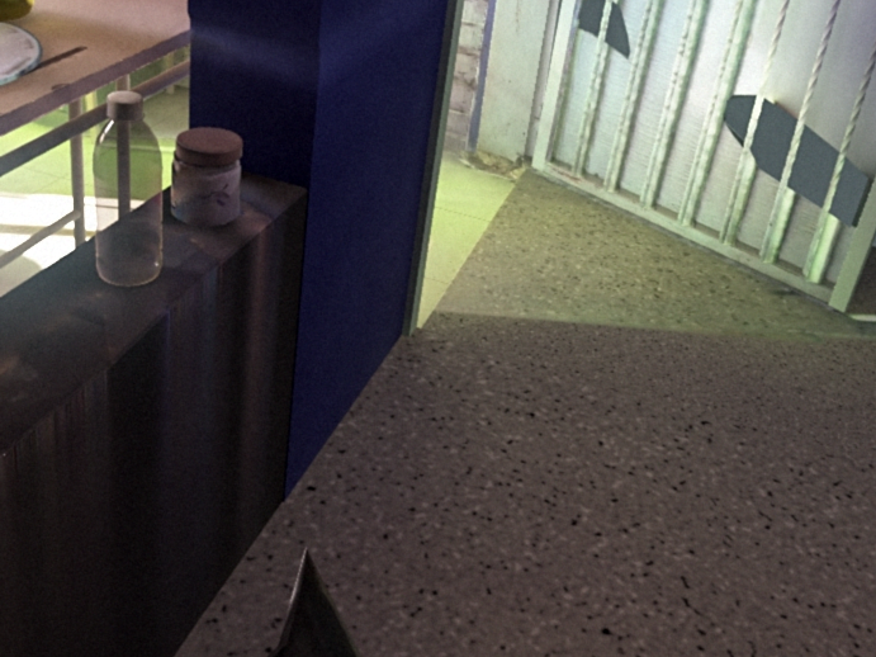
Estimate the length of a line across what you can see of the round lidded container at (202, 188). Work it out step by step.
True span ≈ 7.2 cm
Opposite edges: (171, 187), (239, 190)
Span in the image = √((239 − 171)² + (190 − 187)²) = 68 px
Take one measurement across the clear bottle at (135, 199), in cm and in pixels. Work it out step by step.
True span ≈ 5.9 cm
Opposite edges: (95, 199), (161, 199)
Span in the image = 161 − 95 = 66 px
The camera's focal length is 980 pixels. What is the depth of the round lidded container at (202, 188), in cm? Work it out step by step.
Depth = focal length × true span / span in the image = 980 × 7.2 / 68 = 103.8 cm
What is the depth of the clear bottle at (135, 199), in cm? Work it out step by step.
Depth = focal length × true span / span in the image = 980 × 5.9 / 66 = 87.6 cm
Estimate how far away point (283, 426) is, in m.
1.341
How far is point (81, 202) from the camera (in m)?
1.754
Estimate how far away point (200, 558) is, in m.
1.178
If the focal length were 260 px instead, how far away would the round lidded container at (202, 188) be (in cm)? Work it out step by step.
Depth = focal length × true span / span in the image = 260 × 7.2 / 68 = 27.5 cm
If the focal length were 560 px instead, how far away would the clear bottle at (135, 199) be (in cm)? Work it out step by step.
Depth = focal length × true span / span in the image = 560 × 5.9 / 66 = 50.1 cm
